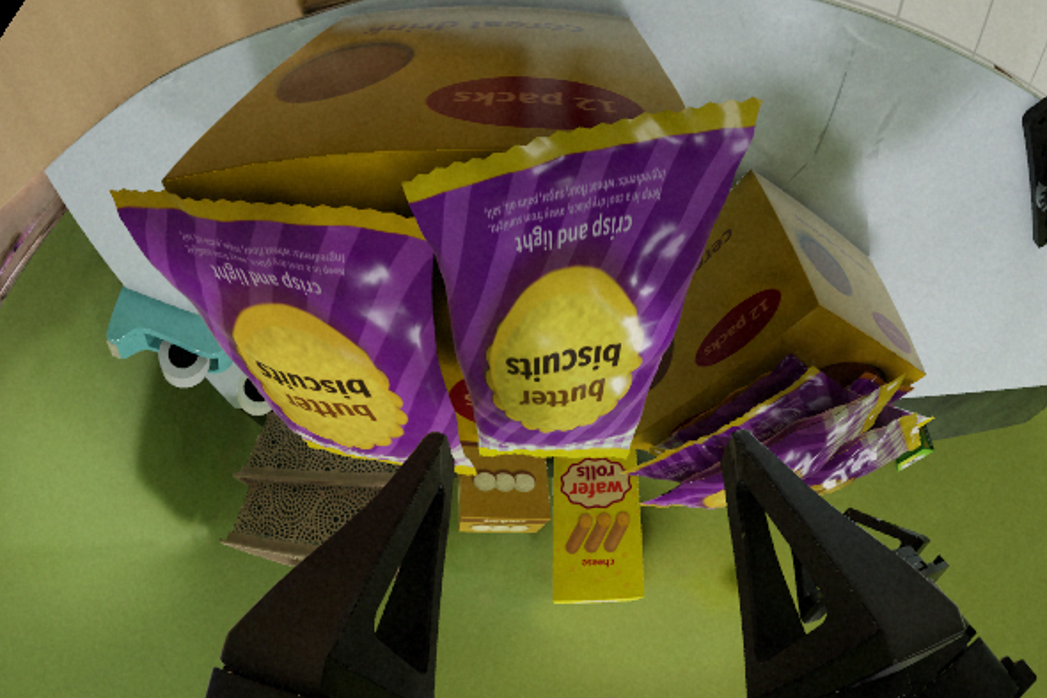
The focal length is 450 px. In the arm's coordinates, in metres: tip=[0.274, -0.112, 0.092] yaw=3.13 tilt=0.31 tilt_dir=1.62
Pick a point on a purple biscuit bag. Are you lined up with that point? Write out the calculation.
Purple biscuit bag: pixel (565, 253)
Going straight down, the gripper lands at: (586, 362)
Offset right in the picture ≈ -0.006 m
Offset up in the picture ≈ 0.039 m
Picture right, in the arm's axes = (cos(yaw), sin(yaw)) = (cos(3.13), sin(3.13)) = (-1.000, 0.012)
Picture up, in the arm's axes = (-sin(yaw), cos(yaw)) = (-0.012, -1.000)
Move = offset right × picture right + offset up × picture up = -0.006 × (-1.000, 0.012) + 0.039 × (-0.012, -1.000) = (0.006, -0.039) m
New position = tip + move = (0.274, -0.112) + (0.006, -0.039) = (0.280, -0.151) m
Length of the move = √(0.006² + (-0.039)²) = 0.039 m
Lined up (within 0.02 m)? 0.039 ≥ 0.02, so no
